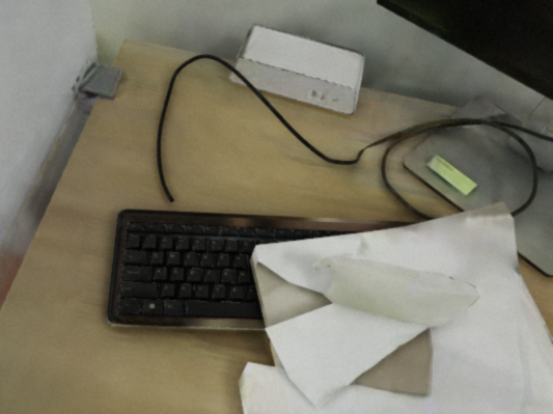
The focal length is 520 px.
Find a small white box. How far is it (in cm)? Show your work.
Position in the image: (310, 59)
Opposite edges: (239, 51), (361, 84)
Size in pixels = sqrt((361 - 239)^2 + (84 - 51)^2) = 126 px
True size ≈ 17.8 cm
Distance from the camera = focal length * true size / size in pixels = 520 * 17.8 / 126 = 73.5 cm
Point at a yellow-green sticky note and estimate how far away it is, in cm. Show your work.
Position in the image: (440, 168)
Opposite edges: (430, 160), (470, 190)
Size in pixels = sqrt((470 - 430)^2 + (190 - 160)^2) = 50 px
True size ≈ 6.6 cm
Distance from the camera = focal length * true size / size in pixels = 520 * 6.6 / 50 = 68.6 cm
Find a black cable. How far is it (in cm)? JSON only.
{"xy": [197, 57], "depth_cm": 74.6}
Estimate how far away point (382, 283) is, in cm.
50.3
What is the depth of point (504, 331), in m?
0.559
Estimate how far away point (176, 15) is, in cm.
86.1
